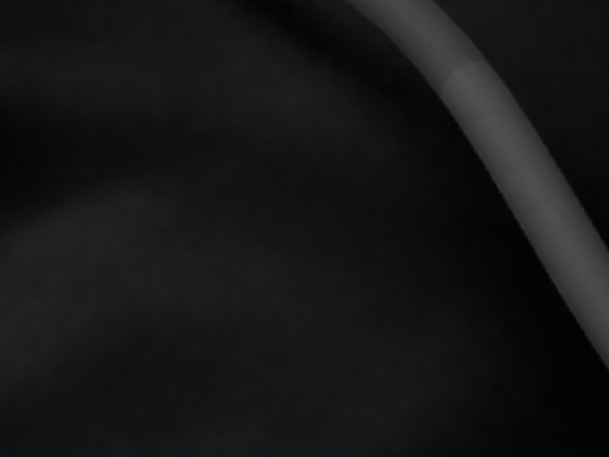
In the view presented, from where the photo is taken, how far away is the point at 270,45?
30.2 cm

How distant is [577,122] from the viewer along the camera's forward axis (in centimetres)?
28.4

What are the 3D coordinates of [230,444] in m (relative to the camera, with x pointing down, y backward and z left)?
(0.031, -0.262, 0.011)

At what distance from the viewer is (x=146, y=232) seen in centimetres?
28.3

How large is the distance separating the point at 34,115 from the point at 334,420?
0.077 m

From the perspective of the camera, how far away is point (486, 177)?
0.281m

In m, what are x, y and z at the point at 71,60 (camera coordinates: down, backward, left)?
(-0.028, -0.304, 0.039)

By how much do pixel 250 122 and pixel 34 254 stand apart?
41 mm

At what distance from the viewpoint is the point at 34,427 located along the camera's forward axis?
0.266 metres

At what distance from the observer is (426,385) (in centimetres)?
26.4

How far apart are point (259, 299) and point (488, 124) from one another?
5.4 centimetres

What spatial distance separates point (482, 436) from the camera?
258 millimetres

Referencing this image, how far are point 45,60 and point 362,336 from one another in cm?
7.7

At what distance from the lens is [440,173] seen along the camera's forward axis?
28.2cm

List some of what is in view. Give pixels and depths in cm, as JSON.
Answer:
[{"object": "cable", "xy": [407, 23], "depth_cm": 24.5}]
